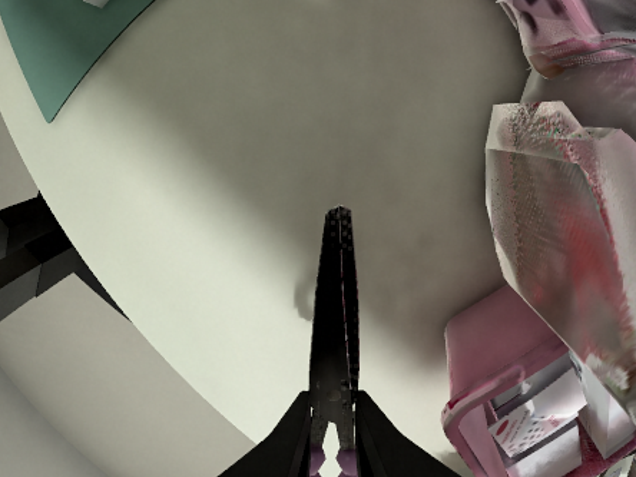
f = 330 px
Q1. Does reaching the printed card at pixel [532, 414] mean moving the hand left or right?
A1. right

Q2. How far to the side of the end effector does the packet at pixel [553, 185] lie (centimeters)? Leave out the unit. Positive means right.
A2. 8.7

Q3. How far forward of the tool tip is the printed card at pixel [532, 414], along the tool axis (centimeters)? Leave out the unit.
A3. 1.6

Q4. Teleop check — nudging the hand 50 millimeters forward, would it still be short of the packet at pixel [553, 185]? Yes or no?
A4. No

